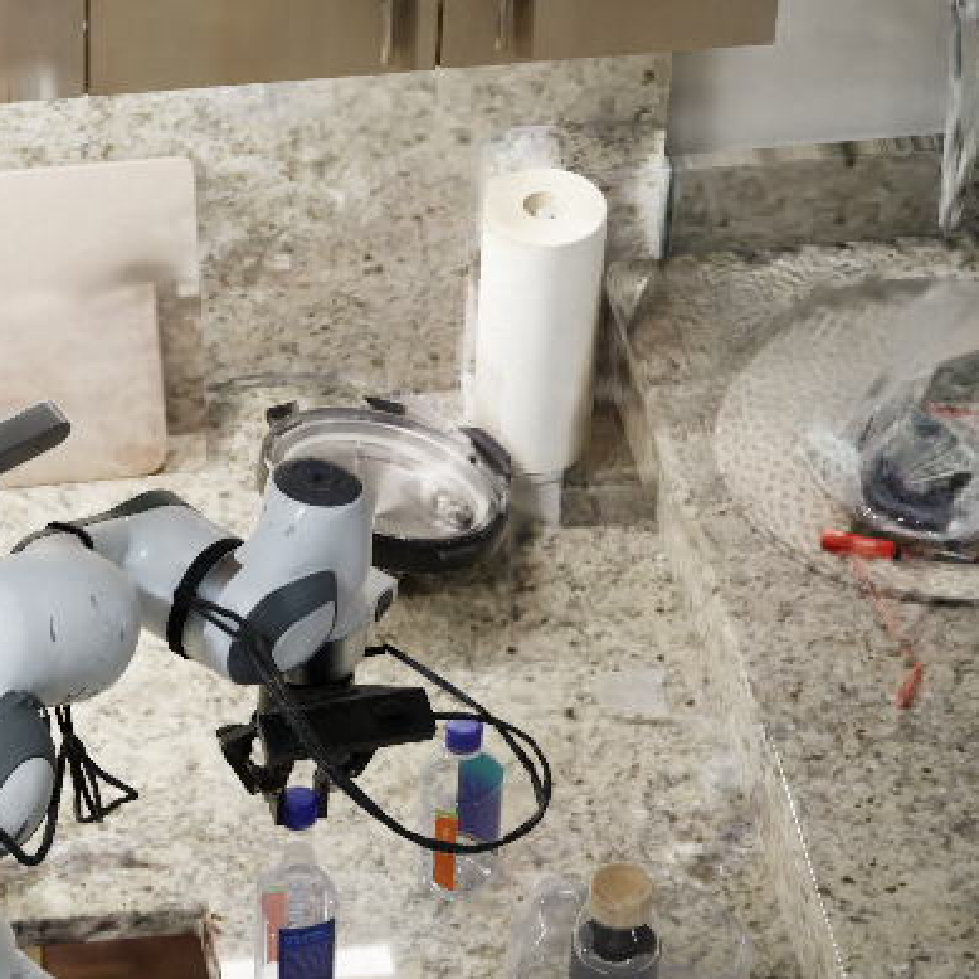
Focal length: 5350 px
For a two-finger grasp, how wide is the paper towel roll at pixel 529,257?
=> 0.11 m
How long is the paper towel roll at pixel 529,257, as best you can tell?
=> 0.29 m
depth from camera for the paper towel roll at pixel 529,257
=> 4.67 m
